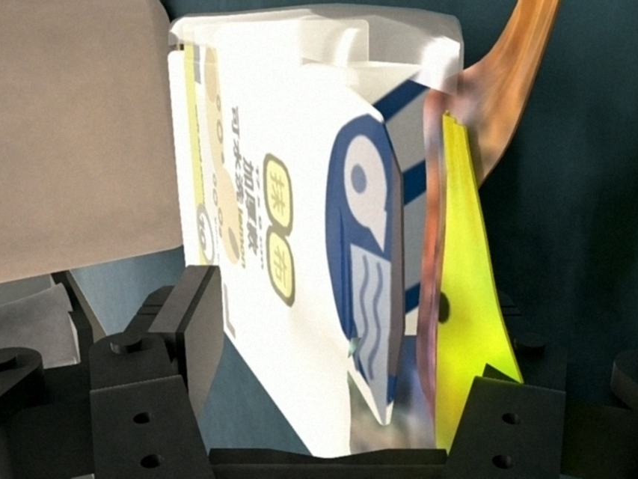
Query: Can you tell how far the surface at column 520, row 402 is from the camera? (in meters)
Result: It's roughly 0.086 m from the lens.
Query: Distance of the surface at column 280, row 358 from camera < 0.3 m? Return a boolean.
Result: true
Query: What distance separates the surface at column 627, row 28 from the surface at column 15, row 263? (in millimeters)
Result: Estimated: 266 mm.
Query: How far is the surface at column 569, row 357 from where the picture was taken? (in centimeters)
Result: 14.4 cm, roughly.
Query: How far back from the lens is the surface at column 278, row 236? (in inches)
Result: Its depth is about 6.6 in.
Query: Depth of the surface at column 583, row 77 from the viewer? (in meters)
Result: 0.130 m.
